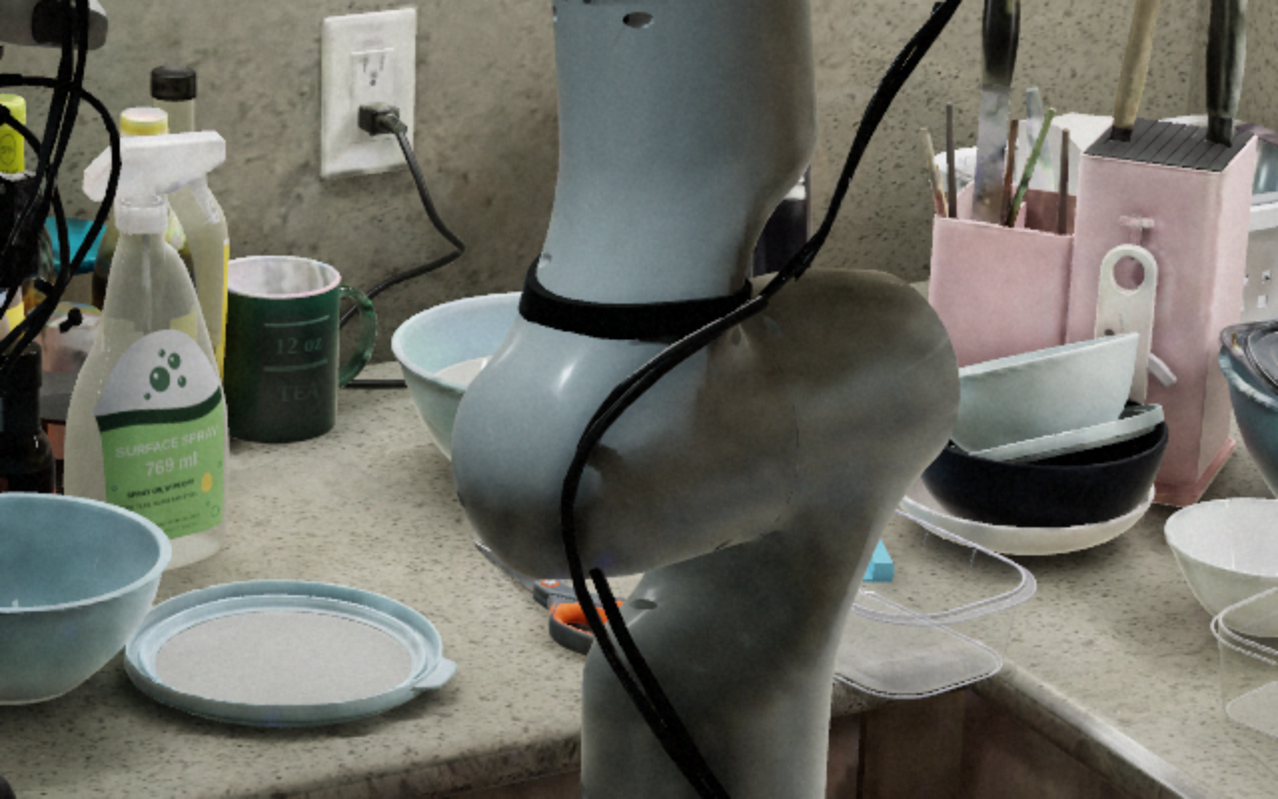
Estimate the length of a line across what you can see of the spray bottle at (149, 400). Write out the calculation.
Physical span ~ 9.9 cm
Edges: (70, 400), (225, 400)
Apparent span = 225 - 70 = 155 px
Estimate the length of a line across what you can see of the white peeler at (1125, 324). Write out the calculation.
Physical span ~ 3.9 cm
Edges: (1094, 330), (1152, 320)
Apparent span = sqrt((1152 - 1094)**2 + (330 - 320)**2) = 59 px
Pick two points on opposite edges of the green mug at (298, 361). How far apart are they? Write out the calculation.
Physical span ~ 13.3 cm
Edges: (295, 443), (304, 258)
Apparent span = sqrt((304 - 295)**2 + (443 - 258)**2) = 185 px
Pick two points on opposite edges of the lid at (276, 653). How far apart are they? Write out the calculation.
Physical span ~ 19.0 cm
Edges: (123, 653), (441, 653)
Apparent span = 441 - 123 = 318 px
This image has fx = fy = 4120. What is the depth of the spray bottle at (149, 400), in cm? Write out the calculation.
Distance = focal length * physical span / apparent span = 4120 * 9.9 / 155 = 263.1 cm
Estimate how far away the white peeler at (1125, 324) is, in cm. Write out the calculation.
Distance = focal length * physical span / apparent span = 4120 * 3.9 / 59 = 272.3 cm
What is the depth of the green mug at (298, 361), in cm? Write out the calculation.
Distance = focal length * physical span / apparent span = 4120 * 13.3 / 185 = 296.2 cm
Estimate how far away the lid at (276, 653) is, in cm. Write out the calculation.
Distance = focal length * physical span / apparent span = 4120 * 19.0 / 318 = 246.2 cm
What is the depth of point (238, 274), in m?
2.846
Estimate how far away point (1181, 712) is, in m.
2.452
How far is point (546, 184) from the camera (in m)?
2.998
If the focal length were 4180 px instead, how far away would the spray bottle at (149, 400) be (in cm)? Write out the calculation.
Distance = focal length * physical span / apparent span = 4180 * 9.9 / 155 = 267.0 cm
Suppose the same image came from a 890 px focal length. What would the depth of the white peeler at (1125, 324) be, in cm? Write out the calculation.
Distance = focal length * physical span / apparent span = 890 * 3.9 / 59 = 58.8 cm
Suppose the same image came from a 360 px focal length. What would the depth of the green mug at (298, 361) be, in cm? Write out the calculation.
Distance = focal length * physical span / apparent span = 360 * 13.3 / 185 = 25.9 cm
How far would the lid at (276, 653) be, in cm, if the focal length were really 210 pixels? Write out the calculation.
Distance = focal length * physical span / apparent span = 210 * 19.0 / 318 = 12.5 cm
